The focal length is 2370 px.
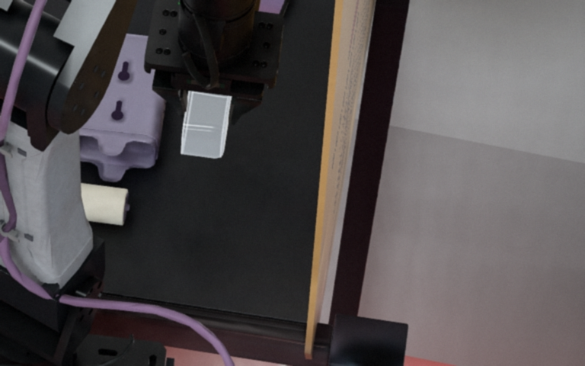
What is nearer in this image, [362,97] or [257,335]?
[257,335]

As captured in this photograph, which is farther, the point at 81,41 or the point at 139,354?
the point at 139,354

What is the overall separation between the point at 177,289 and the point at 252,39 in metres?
0.22

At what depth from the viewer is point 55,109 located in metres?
1.48

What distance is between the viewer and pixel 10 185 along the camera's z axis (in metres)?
1.59

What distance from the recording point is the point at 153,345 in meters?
1.82

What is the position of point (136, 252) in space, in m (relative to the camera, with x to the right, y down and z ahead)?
(-0.126, 0.056, 1.919)

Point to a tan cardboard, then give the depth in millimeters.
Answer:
[345,47], 1653 millimeters

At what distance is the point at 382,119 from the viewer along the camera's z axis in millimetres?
2241

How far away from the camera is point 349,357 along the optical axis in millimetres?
1895

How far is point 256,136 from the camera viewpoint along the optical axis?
6.537 feet

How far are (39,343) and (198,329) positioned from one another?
0.12 m

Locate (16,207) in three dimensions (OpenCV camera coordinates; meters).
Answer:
(-0.188, 0.017, 1.615)

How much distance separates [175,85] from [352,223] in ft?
1.95

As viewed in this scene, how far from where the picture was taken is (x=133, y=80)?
6.444 feet

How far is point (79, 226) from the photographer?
167.2cm

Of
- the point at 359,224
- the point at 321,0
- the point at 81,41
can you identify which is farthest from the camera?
the point at 359,224

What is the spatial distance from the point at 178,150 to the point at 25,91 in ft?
1.64
